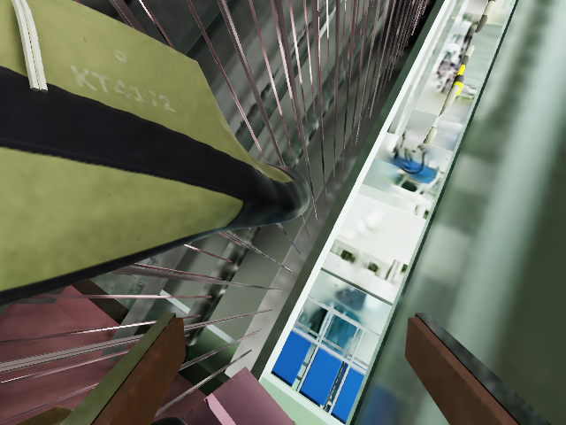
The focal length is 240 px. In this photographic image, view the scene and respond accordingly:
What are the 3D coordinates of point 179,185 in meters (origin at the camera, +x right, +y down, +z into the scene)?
(-0.042, -0.011, 0.098)

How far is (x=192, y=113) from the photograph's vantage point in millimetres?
123

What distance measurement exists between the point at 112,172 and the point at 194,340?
0.85 meters

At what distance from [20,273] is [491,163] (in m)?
0.61

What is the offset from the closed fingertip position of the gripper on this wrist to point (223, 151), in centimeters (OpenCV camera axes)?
(-3.5, -7.3, 4.3)

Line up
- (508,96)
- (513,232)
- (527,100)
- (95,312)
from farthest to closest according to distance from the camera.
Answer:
1. (95,312)
2. (508,96)
3. (527,100)
4. (513,232)

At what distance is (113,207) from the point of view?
3.01 inches

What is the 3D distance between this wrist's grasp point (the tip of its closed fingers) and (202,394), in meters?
0.78

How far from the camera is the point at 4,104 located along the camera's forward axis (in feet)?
0.20

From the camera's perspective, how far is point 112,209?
0.08 m

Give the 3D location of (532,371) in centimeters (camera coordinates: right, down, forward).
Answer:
(19.3, 12.3, 18.9)

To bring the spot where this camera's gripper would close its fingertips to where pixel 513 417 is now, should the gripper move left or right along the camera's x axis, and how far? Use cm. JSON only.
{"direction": "right", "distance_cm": 4.0}

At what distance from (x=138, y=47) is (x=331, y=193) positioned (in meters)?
0.78

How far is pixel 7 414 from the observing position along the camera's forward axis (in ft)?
1.49

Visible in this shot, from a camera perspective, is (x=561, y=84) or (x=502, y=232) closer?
(x=502, y=232)

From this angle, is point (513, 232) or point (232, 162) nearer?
point (232, 162)

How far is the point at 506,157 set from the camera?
0.40m

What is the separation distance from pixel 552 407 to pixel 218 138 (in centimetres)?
27.6

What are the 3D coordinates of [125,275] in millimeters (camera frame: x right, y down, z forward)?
(-691, 277, 1069)

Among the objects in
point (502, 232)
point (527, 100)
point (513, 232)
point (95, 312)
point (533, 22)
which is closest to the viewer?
point (513, 232)

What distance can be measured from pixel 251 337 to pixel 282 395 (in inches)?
6.92

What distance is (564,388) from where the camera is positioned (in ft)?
0.53

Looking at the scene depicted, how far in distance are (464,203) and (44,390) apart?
98.0 cm

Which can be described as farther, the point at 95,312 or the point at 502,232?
the point at 95,312

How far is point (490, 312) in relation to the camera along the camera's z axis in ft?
0.88

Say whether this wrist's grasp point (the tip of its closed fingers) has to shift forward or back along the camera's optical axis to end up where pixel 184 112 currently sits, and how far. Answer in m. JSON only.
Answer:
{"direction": "forward", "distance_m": 0.036}

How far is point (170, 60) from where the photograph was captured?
121 millimetres
